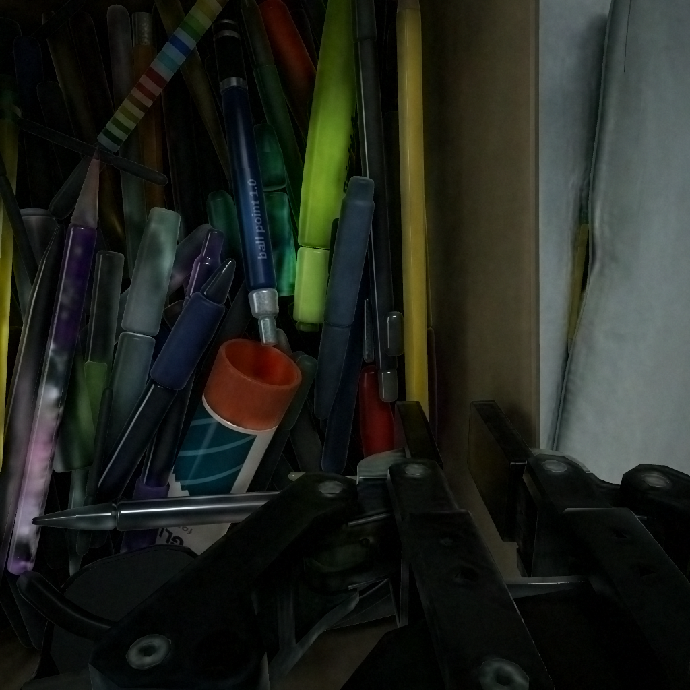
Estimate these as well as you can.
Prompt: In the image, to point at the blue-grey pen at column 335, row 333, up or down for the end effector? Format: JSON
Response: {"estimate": "up"}

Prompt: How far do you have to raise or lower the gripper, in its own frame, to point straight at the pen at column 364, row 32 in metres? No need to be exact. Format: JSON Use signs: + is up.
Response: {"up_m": 0.11}

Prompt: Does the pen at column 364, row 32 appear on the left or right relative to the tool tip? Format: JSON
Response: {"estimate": "left"}

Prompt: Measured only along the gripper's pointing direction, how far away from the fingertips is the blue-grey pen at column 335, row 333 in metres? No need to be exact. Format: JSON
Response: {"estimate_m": 0.03}

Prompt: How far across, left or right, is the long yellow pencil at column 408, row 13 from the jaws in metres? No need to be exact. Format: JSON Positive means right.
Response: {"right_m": -0.01}

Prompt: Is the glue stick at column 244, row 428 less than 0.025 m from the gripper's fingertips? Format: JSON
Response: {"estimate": false}

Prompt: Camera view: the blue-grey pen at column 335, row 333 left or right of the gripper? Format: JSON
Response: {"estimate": "left"}

